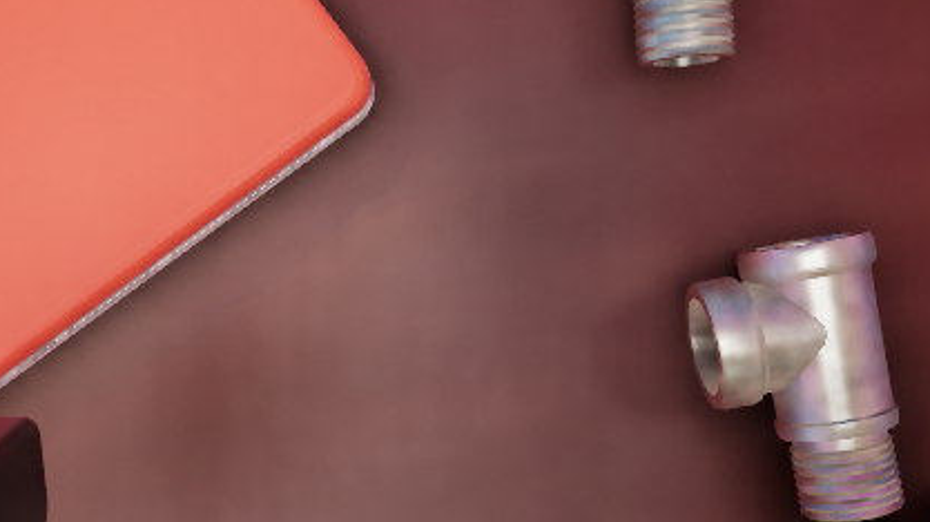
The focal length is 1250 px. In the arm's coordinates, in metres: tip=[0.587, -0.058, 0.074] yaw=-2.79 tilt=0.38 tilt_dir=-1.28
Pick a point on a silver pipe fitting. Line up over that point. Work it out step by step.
Silver pipe fitting: pixel (835, 378)
Going straight down, the gripper lands at: (466, 384)
Offset right in the picture ≈ 0.067 m
Offset up in the picture ≈ 0.003 m
Picture right, in the arm's axes = (cos(yaw), sin(yaw)) = (cos(-2.79), sin(-2.79)) = (-0.939, -0.344)
Picture up, in the arm's axes = (-sin(yaw), cos(yaw)) = (0.344, -0.939)
Move = offset right · picture right + offset up · picture up = 0.067 · (-0.939, -0.344) + 0.003 · (0.344, -0.939) = (-0.062, -0.026) m
Goal = tip + move = (0.587, -0.058) + (-0.062, -0.026) = (0.525, -0.084) m
Length of the move = √((-0.062)² + (-0.026)²) = 0.067 m
Already lined up (within 0.02 m)? 0.067 ≥ 0.02, so no
